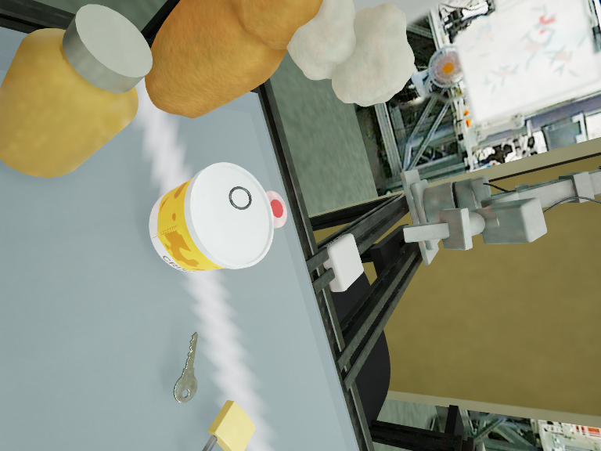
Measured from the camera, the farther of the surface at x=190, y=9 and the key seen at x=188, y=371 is the key seen at x=188, y=371.
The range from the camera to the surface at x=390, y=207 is 0.59 metres.
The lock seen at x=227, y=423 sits 0.20 metres from the camera.
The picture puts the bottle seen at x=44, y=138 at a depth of 0.12 metres.
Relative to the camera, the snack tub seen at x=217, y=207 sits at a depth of 0.18 metres.
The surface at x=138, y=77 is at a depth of 0.10 metres.
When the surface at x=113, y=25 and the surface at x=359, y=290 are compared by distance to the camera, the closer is the surface at x=113, y=25.
